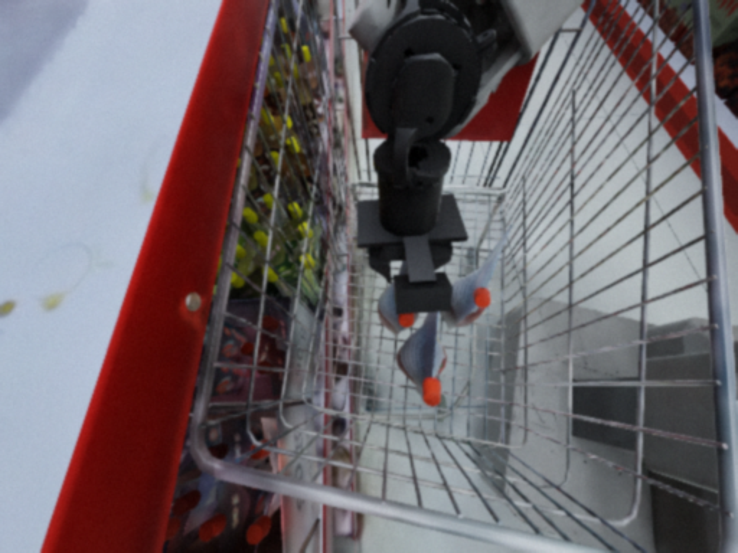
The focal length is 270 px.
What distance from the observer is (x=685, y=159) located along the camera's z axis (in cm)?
114.3

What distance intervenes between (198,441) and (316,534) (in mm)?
319

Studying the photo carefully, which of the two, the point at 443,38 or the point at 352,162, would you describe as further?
the point at 352,162

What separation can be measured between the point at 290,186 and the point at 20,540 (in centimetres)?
49.8

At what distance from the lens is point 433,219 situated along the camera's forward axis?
0.243 meters

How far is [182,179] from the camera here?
0.147 metres

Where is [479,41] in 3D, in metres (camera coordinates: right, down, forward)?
(0.058, -0.124, 0.141)

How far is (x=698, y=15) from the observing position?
8.70 inches

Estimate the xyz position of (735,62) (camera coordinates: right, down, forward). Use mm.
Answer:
(1381, -806, 1010)

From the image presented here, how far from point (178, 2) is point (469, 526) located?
47.1cm

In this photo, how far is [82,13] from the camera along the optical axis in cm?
25.7

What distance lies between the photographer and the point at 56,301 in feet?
0.445

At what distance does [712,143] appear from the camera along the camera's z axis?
7.53 inches

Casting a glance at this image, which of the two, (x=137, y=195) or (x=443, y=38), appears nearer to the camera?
(x=443, y=38)

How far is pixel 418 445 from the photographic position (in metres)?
0.813

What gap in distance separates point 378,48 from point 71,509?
0.225 m

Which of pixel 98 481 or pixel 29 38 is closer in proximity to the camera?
pixel 98 481
